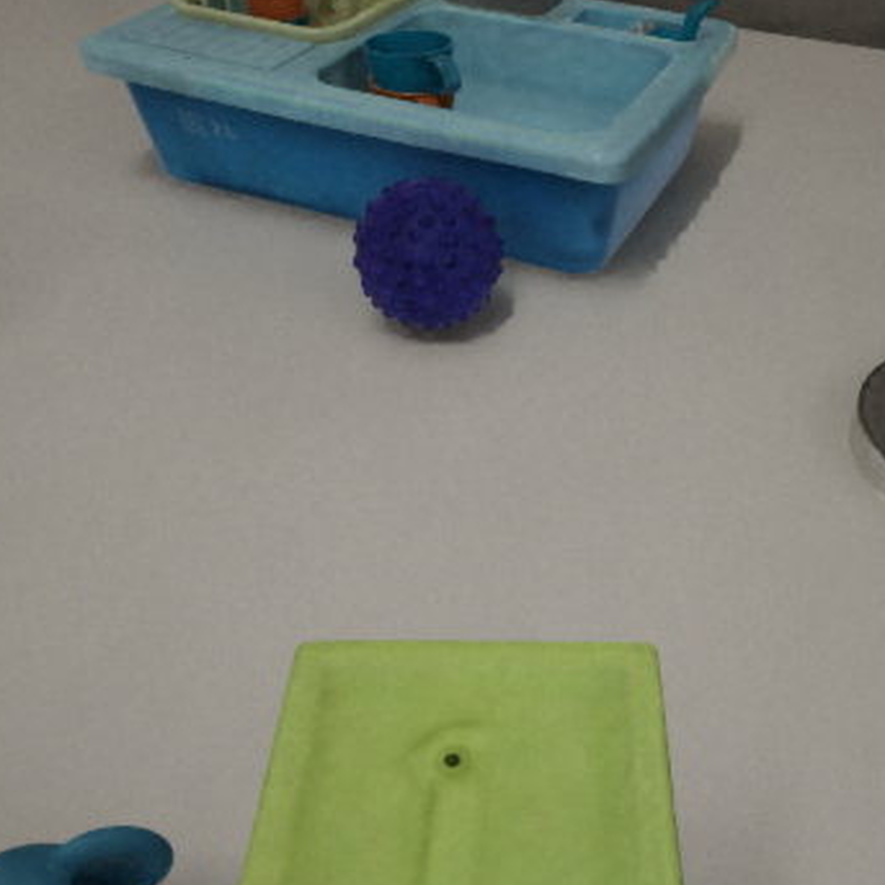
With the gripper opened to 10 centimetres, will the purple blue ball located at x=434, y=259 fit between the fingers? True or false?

True.

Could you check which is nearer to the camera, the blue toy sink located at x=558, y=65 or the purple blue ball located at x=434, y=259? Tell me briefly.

Closer: the purple blue ball

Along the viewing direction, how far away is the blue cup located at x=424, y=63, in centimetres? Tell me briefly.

I'd estimate 60.5 centimetres.

